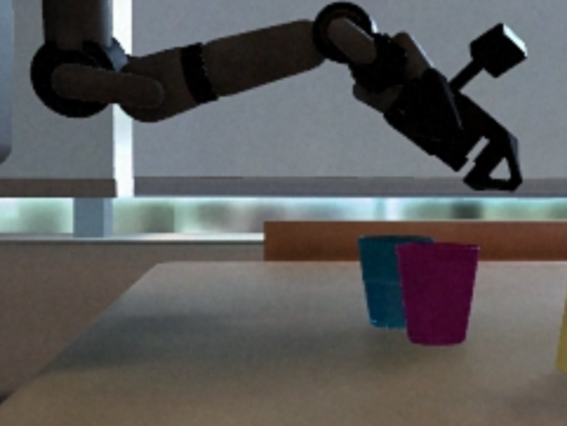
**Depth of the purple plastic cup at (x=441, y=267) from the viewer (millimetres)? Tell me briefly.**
942 mm from the camera.

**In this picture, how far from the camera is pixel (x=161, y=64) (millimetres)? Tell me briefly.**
1169 mm.

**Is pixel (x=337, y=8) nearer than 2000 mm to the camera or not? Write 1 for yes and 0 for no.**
1

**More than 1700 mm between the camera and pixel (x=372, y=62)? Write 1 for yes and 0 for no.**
0

